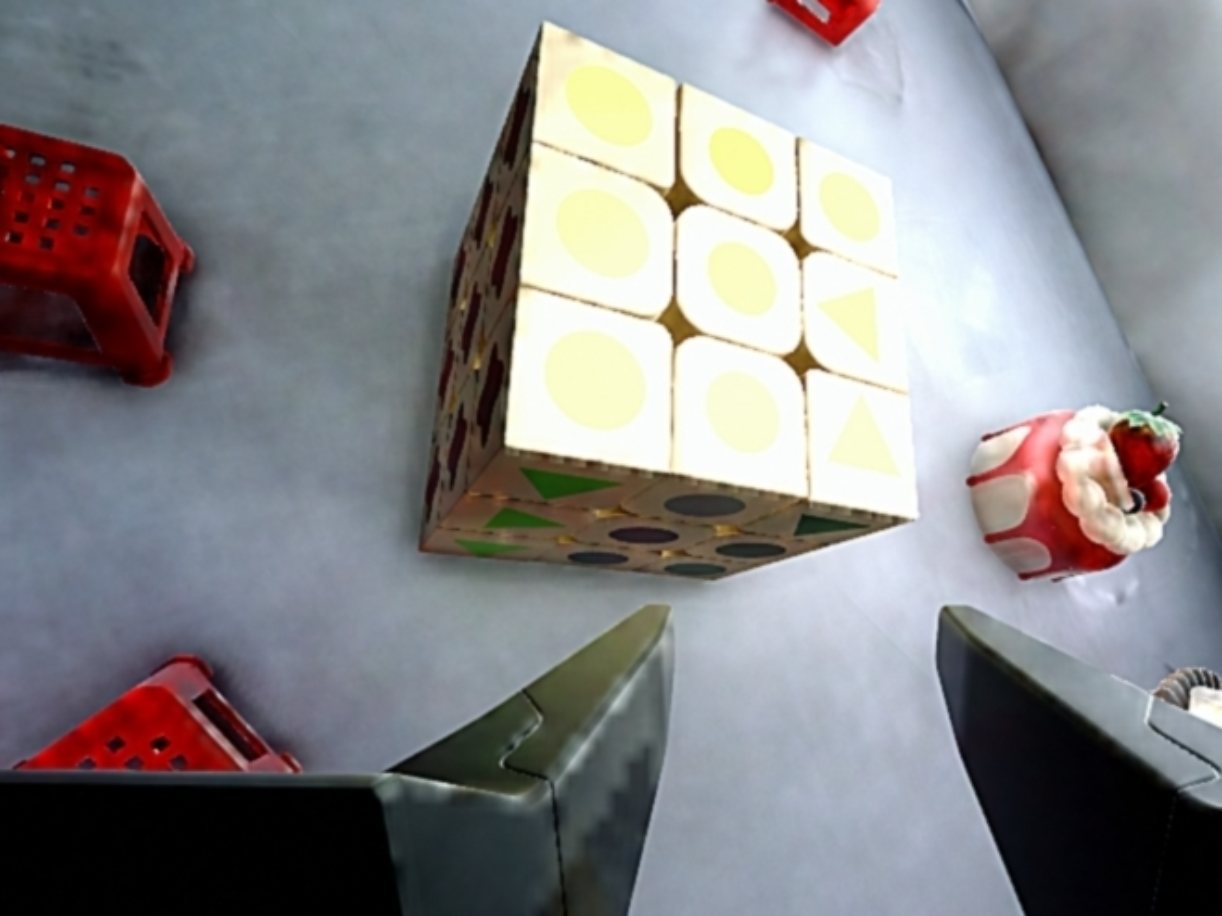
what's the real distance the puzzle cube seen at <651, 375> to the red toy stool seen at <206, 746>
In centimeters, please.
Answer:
9.9
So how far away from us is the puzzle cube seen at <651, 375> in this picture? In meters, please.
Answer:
0.128
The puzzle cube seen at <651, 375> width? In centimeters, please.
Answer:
11.1
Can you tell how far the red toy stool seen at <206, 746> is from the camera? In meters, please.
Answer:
0.122
